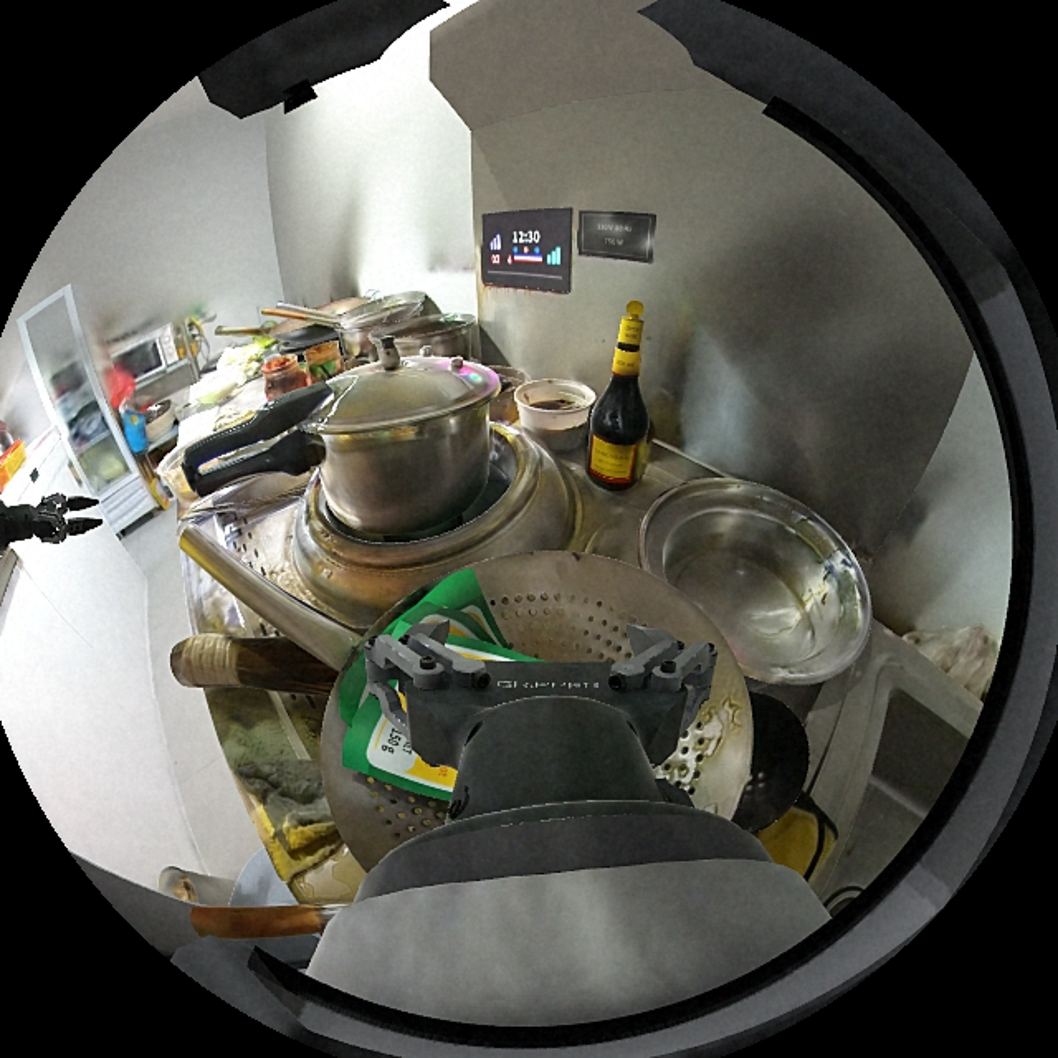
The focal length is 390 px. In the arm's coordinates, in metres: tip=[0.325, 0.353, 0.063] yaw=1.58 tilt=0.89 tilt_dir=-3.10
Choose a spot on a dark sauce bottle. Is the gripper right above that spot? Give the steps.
Dark sauce bottle: pixel (610, 414)
Where the gripper would land: (536, 673)
Gap right in the picture ≈ 0.103 m
Gap up in the picture ≈ 0.363 m
Picture right, in the arm's axes = (cos(yaw), sin(yaw)) = (cos(1.58), sin(1.58)) = (-0.009, 1.000)
Picture up, in the arm's axes = (-sin(yaw), cos(yaw)) = (-1.000, -0.009)
Move = gap right × picture right + gap up × picture up = 0.103 × (-0.009, 1.000) + 0.363 × (-1.000, -0.009) = (-0.364, 0.100) m
Goal = tip + move = (0.325, 0.353) + (-0.364, 0.100) = (-0.039, 0.453) m
Distance to move = √((-0.364)² + 0.100²) = 0.377 m
Lined up (within 0.02 m)? 0.377 ≥ 0.02, so no
